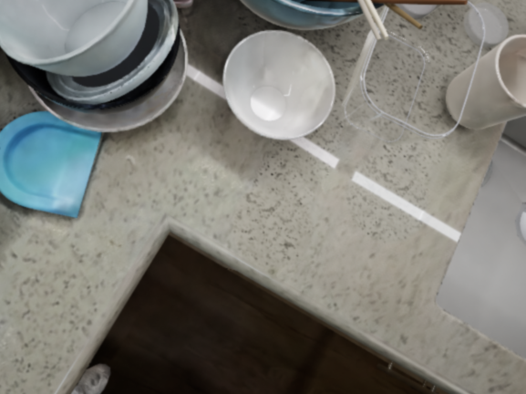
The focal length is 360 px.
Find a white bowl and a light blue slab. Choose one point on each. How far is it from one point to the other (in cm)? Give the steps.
White bowl: pixel (292, 89), depth ≈ 45.0 cm
Light blue slab: pixel (56, 161), depth ≈ 39.6 cm
Gap in the image plane ≈ 28.7 cm
Depth gap = 45.0 − 39.6 = 5.4 cm
Straight-line distance = √(gap in the image plane² + depth gap²) = √(28.7² + 5.4²) = 29.2 cm
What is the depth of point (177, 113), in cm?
43.4
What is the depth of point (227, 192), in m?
0.43
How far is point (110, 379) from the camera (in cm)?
113.7
